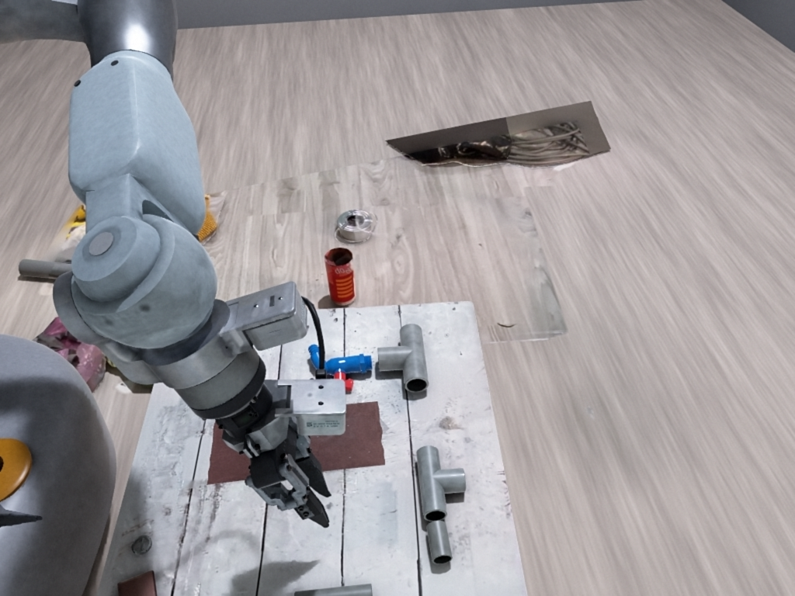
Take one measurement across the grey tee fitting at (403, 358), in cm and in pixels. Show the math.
Actual size ≈ 6.4 cm
Endpoints: (378, 362), (425, 356)
Size in the image = sqrt((425 - 378)^2 + (362 - 356)^2) = 47 px
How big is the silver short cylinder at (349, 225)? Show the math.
Actual size ≈ 7.6 cm
Endpoints: (337, 225), (370, 225)
Size in the image = 370 - 337 = 33 px
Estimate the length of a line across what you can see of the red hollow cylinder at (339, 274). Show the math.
Actual size ≈ 12.3 cm
Endpoints: (337, 247), (342, 305)
Size in the image = sqrt((342 - 337)^2 + (305 - 247)^2) = 58 px
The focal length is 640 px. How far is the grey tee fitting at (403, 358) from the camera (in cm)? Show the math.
Distance = focal length * actual size / size in the image = 640 * 6.4 / 47 = 87.1 cm
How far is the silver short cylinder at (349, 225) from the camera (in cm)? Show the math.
Distance = focal length * actual size / size in the image = 640 * 7.6 / 33 = 147.4 cm
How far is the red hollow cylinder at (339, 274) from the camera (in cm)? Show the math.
Distance = focal length * actual size / size in the image = 640 * 12.3 / 58 = 135.7 cm
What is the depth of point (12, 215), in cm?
159.5
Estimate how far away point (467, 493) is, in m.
0.73
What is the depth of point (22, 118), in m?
1.97
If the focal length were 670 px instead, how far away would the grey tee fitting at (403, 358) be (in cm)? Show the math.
Distance = focal length * actual size / size in the image = 670 * 6.4 / 47 = 91.2 cm
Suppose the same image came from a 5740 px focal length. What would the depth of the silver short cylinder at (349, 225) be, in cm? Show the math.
Distance = focal length * actual size / size in the image = 5740 * 7.6 / 33 = 1321.9 cm
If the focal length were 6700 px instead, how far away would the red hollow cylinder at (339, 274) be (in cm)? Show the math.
Distance = focal length * actual size / size in the image = 6700 * 12.3 / 58 = 1420.9 cm
